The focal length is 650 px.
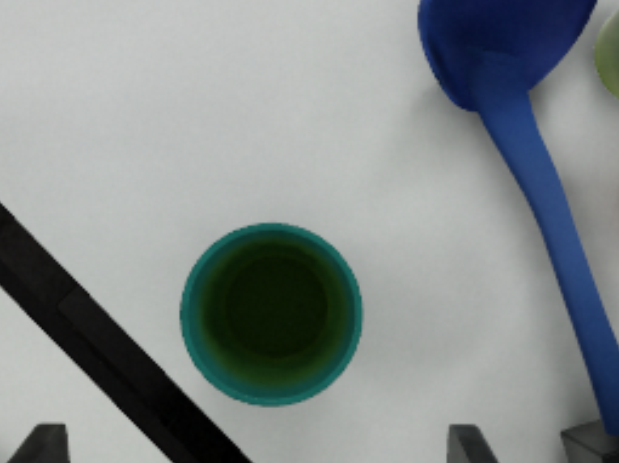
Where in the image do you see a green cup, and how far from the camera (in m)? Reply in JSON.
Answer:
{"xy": [292, 345], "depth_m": 0.306}

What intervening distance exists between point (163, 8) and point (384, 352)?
19.9 cm

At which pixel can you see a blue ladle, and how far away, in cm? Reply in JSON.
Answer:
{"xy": [527, 8], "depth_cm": 30.1}

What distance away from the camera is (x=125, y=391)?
12.47 inches

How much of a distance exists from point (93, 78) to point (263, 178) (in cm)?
9.6

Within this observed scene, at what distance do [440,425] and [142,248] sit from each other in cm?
16.6

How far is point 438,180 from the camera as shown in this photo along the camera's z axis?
317 mm

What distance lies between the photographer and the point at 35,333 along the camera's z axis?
0.297 meters

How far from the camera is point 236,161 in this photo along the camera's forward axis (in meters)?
0.316

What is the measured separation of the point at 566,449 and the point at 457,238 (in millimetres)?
110

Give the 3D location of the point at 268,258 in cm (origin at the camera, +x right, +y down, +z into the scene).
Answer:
(-2.0, 1.3, 30.8)

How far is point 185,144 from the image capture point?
0.316m

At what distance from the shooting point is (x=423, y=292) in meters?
0.313

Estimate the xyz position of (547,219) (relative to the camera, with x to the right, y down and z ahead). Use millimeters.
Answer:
(105, -5, 290)

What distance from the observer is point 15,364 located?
0.971ft

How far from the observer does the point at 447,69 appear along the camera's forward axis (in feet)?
1.004
